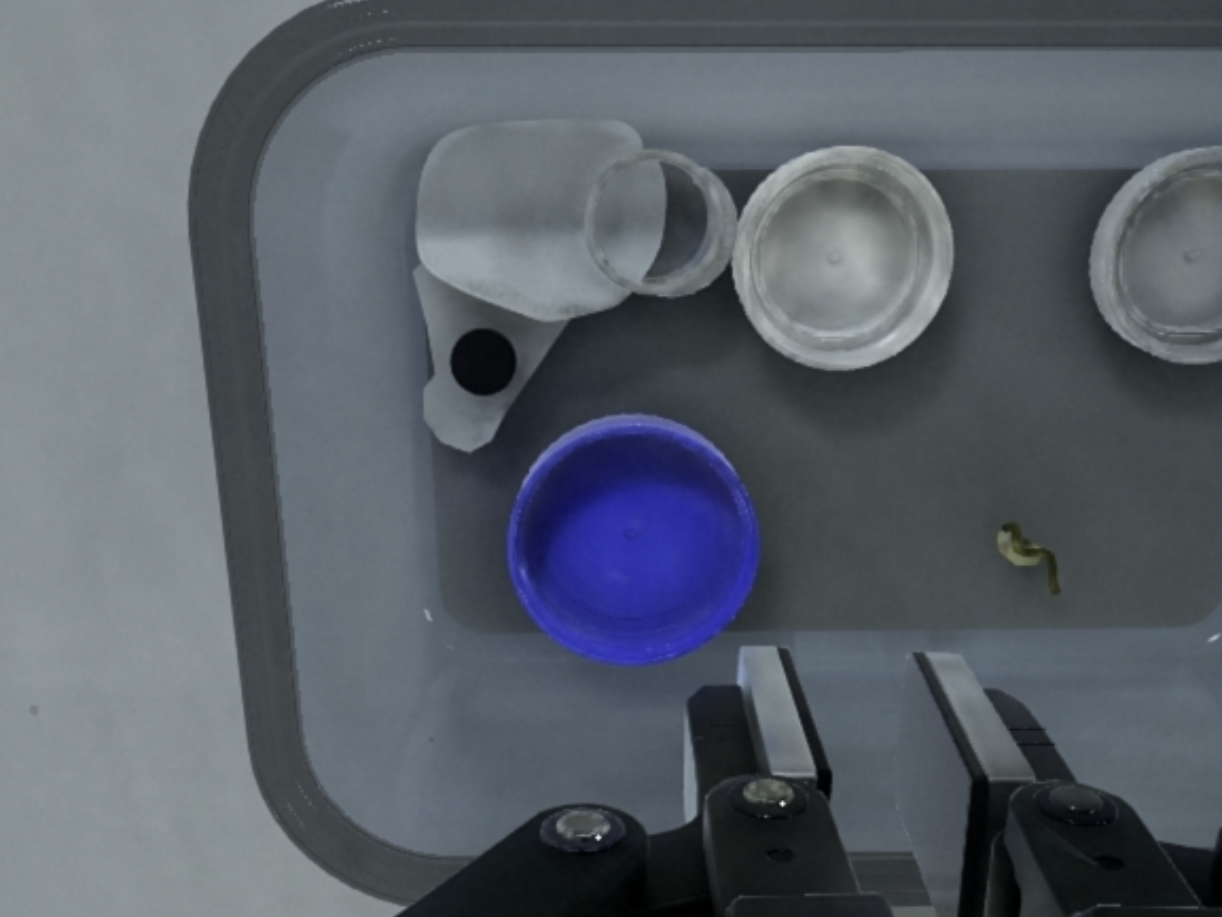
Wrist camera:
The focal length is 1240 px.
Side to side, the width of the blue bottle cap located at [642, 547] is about 0.040 m.
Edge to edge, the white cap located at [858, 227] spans 0.032 m.
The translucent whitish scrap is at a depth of 0.185 m.
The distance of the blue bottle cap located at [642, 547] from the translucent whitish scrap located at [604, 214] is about 0.054 m.
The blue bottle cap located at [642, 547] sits 0.206 m from the camera.
